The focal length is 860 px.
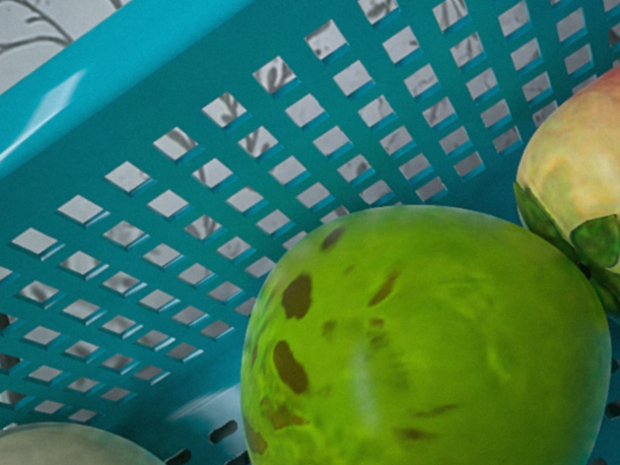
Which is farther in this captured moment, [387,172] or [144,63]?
[387,172]

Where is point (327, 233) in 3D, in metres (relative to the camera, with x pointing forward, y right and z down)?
(0.173, 0.003, 0.000)

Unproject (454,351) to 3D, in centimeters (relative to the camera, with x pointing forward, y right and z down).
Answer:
(14.3, 2.4, 2.0)

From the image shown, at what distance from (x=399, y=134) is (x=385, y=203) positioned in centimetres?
3.8

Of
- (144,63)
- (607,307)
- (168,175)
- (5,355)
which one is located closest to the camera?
(144,63)

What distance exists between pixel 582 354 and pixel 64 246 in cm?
9.7

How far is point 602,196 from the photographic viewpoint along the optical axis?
0.161 metres

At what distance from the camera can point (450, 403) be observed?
0.467ft

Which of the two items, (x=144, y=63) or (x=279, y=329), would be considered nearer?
(x=144, y=63)

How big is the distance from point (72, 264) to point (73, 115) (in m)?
0.127

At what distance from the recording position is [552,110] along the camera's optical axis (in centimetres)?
22.0

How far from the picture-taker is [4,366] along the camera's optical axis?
0.842 feet

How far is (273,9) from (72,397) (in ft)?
0.389

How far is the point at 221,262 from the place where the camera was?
189mm

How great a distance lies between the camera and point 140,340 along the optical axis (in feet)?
0.798

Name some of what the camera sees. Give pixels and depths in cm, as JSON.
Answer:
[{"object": "turquoise plastic basket", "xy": [260, 0], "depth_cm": 13.0}, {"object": "light green guava", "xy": [428, 304], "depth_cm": 14.6}]

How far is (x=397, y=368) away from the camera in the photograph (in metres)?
0.144

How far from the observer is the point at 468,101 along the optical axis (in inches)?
7.05
